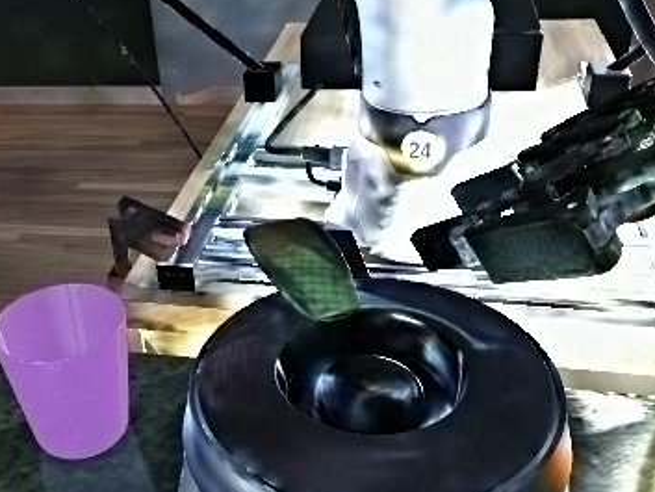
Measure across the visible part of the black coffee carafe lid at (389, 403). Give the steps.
Physical size ≈ 11.2 cm
Edge pixels: (228, 323), (521, 469)
Size in the image = √((521 - 228)² + (469 - 323)²) = 327 px
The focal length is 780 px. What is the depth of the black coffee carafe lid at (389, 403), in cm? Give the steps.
Depth = focal length × physical size / size in the image = 780 × 11.2 / 327 = 26.7 cm
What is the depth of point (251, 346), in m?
0.278
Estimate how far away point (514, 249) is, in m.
0.311
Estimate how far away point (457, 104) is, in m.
0.667
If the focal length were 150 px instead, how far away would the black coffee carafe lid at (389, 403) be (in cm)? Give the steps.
Depth = focal length × physical size / size in the image = 150 × 11.2 / 327 = 5.1 cm
